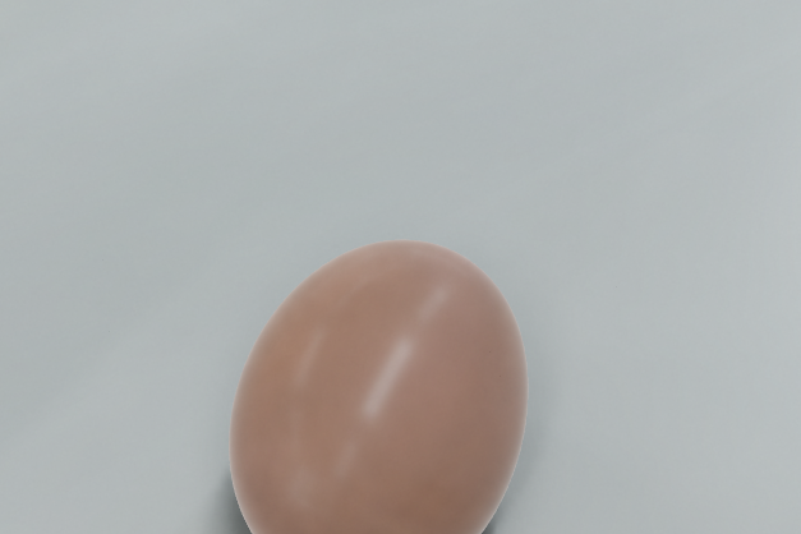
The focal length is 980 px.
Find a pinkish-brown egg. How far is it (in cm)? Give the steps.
Position in the image: (369, 410)
Endpoints: (241, 371), (517, 463)
Span in the image = sqrt((517 - 241)^2 + (463 - 371)^2) = 291 px
Physical span: about 4.2 cm
Depth = focal length * physical span / span in the image = 980 * 4.2 / 291 = 14.1 cm
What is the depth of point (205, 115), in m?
0.270
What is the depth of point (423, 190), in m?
0.238
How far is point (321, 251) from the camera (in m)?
0.220
